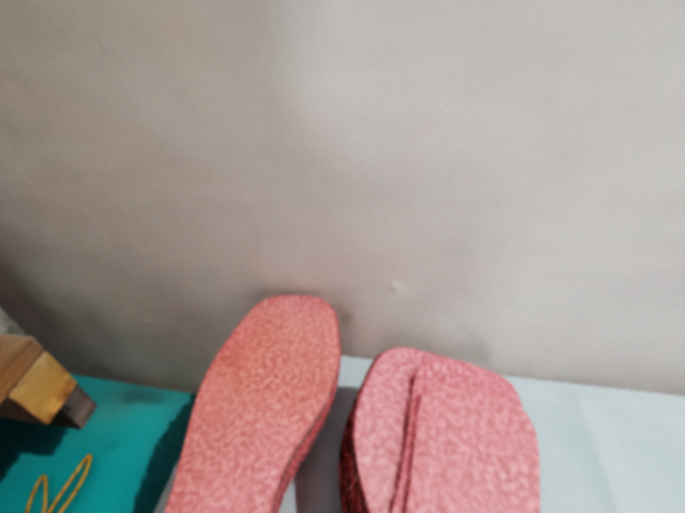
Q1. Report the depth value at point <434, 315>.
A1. 27.2 cm.

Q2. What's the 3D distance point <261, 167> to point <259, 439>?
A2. 16.3 cm.

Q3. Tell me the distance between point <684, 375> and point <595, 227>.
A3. 16.8 cm.

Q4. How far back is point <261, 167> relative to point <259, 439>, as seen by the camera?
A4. 3.1 cm.

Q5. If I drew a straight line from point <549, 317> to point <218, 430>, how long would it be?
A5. 23.9 cm.

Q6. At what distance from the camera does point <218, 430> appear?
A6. 18.0 cm.

